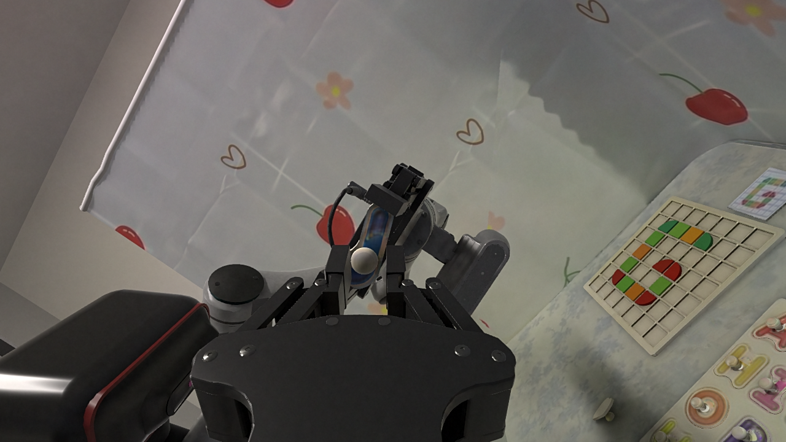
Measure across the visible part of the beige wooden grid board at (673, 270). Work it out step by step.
Real size ≈ 22.1 cm
Endpoints: (620, 324), (731, 213)
Size in pixels = √((731 − 620)² + (324 − 213)²) = 157 px
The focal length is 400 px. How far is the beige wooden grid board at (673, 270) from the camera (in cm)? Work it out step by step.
Depth = focal length × real size / size in pixels = 400 × 22.1 / 157 = 56.3 cm
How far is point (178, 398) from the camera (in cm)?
28.5
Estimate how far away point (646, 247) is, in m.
0.67
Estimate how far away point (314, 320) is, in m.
0.12
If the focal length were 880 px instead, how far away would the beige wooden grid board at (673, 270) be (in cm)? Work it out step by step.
Depth = focal length × real size / size in pixels = 880 × 22.1 / 157 = 123.9 cm
